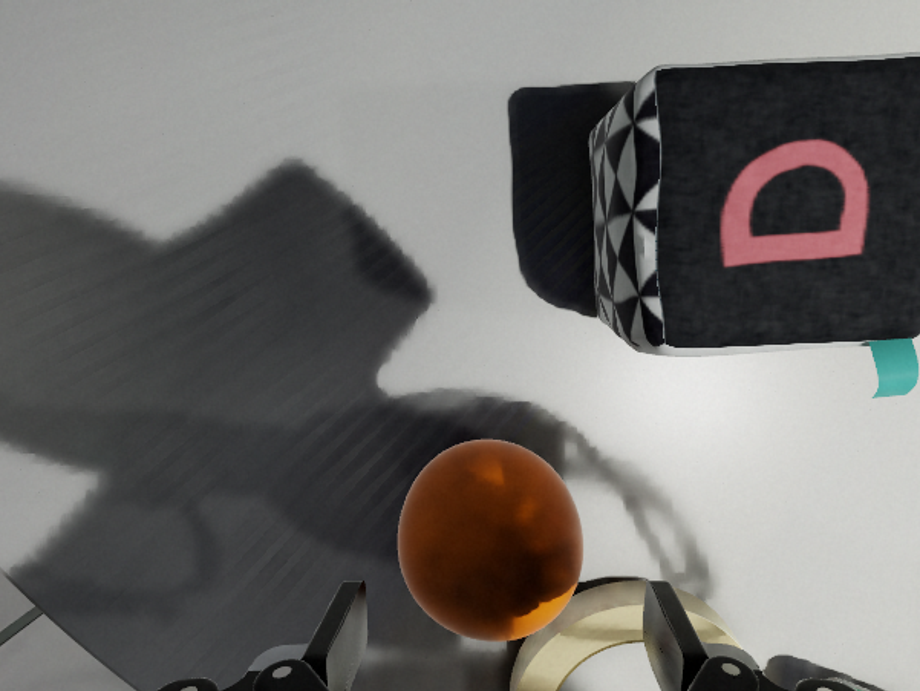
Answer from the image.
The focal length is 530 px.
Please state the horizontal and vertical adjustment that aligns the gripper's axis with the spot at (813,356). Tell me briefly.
Shift 5.2 inches right and 2.7 inches up.

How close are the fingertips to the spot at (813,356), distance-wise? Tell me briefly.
About 6.3 inches straight-line.

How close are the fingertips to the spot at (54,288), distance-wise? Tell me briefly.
About 8.4 inches straight-line.

